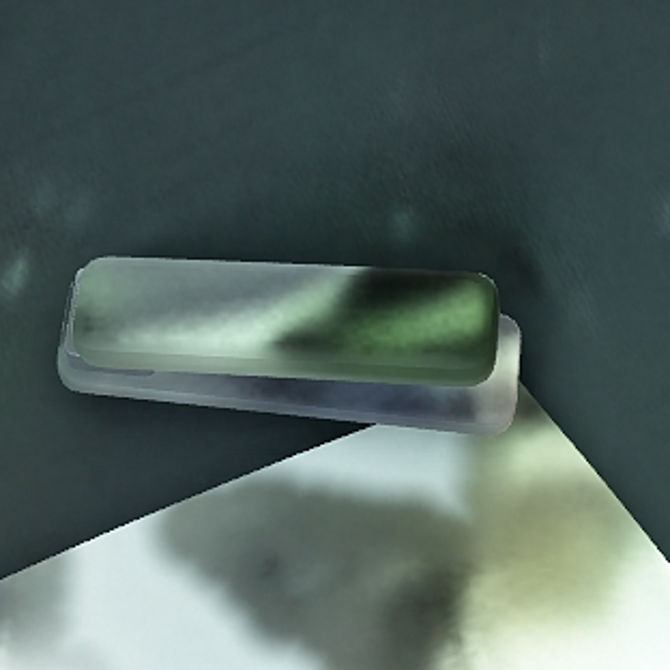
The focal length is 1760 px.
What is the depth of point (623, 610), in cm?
43.2
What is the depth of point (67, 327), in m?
0.44
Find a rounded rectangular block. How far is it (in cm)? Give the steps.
Position in the image: (312, 357)
Edges: (64, 310), (519, 358)
Span in pixels = √((519 − 64)² + (358 − 310)²) = 458 px
True span ≈ 11.5 cm
Distance = focal length × true span ÷ span in pixels = 1760 × 11.5 ÷ 458 = 44.2 cm
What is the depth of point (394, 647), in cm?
43.1
